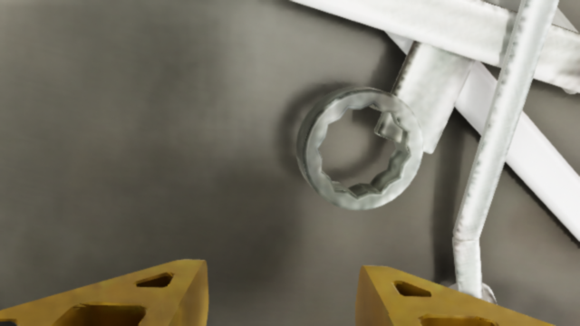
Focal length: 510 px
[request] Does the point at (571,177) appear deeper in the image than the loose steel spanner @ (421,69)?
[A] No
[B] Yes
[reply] B
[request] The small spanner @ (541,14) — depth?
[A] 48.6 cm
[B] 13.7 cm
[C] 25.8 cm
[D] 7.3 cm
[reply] B
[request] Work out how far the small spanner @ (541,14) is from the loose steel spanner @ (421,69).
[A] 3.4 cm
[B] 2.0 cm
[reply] A
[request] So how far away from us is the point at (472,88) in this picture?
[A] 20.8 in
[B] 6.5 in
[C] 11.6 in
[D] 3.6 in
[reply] B
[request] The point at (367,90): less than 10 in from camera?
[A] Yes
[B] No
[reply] A
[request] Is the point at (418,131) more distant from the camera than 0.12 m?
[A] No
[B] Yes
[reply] B
